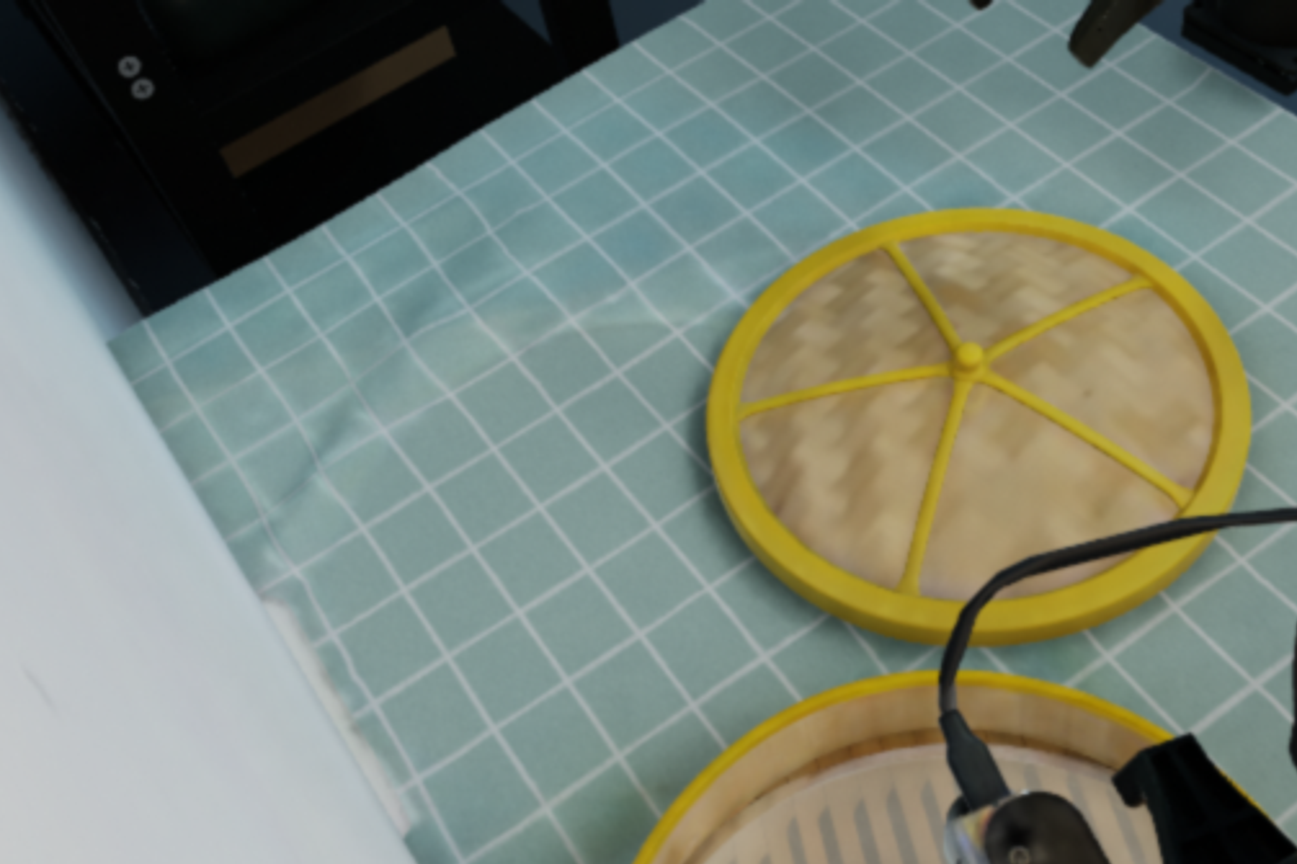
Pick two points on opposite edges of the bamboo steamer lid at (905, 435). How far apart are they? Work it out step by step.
True size ≈ 25.9 cm
Edge pixels: (729, 519), (1201, 296)
Apparent size = √((1201 - 729)² + (519 - 296)²) = 522 px
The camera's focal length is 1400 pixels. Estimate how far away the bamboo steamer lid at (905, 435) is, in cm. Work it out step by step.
Depth = focal length × true size / apparent size = 1400 × 25.9 / 522 = 69.5 cm
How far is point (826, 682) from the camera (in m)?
0.620
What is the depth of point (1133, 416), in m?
0.647
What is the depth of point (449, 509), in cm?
71.0
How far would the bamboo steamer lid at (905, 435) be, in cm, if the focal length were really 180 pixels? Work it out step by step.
Depth = focal length × true size / apparent size = 180 × 25.9 / 522 = 8.9 cm
